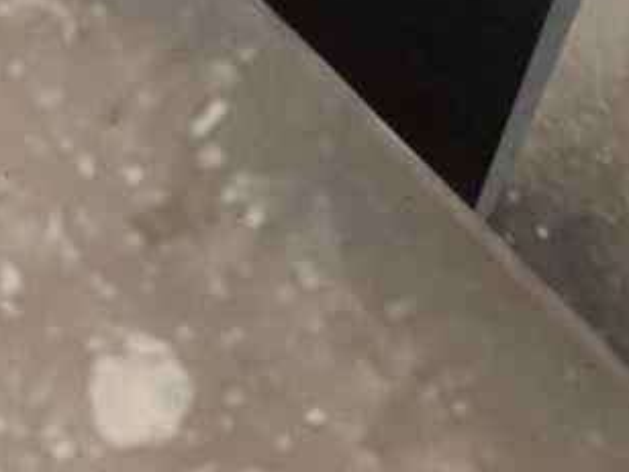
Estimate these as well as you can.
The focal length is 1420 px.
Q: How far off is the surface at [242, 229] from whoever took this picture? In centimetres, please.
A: 20.9
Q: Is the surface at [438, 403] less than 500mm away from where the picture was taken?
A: yes
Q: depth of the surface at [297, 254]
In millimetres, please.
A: 207
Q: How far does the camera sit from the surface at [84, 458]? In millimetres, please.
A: 198
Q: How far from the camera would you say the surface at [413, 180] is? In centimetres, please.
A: 21.1
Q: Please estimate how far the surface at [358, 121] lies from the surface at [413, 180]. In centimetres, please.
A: 1.2
